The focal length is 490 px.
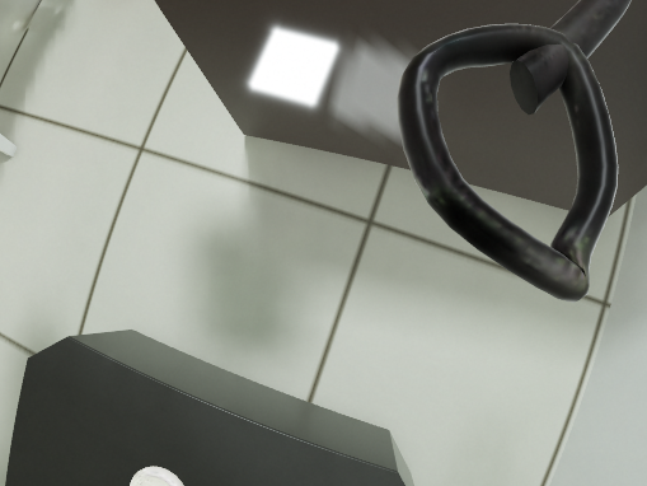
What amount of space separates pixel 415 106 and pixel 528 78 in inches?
0.81

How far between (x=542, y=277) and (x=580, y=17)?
4.8cm

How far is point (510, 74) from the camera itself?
8.0cm

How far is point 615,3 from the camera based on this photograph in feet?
0.24

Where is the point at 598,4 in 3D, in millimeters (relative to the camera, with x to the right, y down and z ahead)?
(49, -45, 73)

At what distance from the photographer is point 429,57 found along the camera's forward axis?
73 millimetres

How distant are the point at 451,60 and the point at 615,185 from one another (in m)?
0.03

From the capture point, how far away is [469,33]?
74 millimetres

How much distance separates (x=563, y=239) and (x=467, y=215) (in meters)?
0.02

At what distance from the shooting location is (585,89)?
7.1 cm

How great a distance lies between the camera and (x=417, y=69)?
0.242ft

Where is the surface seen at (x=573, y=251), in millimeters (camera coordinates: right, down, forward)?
(38, 1, 69)

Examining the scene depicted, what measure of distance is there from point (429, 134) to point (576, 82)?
0.03 metres

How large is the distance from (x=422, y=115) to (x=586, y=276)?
36mm

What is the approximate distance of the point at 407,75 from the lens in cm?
7.5

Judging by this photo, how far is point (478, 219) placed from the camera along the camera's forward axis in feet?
0.23

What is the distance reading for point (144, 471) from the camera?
0.252 ft

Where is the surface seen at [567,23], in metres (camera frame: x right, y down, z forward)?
(0.042, -0.039, 0.074)
